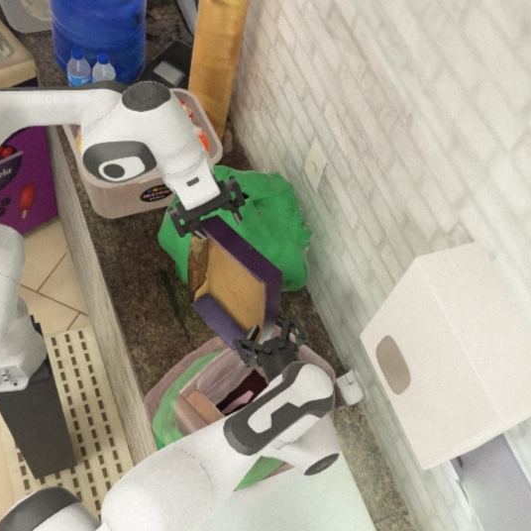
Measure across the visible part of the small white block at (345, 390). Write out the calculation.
True size ≈ 9.0 cm
Endpoints: (339, 374), (351, 406)
Size in the image = √((351 − 339)² + (406 − 374)²) = 34 px
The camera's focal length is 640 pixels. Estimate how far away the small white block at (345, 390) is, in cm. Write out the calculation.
Distance from the camera = focal length × true size / size in the image = 640 × 9.0 / 34 = 169.4 cm
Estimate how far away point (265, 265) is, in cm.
117.7
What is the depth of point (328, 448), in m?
1.066
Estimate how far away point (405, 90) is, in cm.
116.7
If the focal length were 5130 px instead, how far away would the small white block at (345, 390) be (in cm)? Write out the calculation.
Distance from the camera = focal length × true size / size in the image = 5130 × 9.0 / 34 = 1357.9 cm
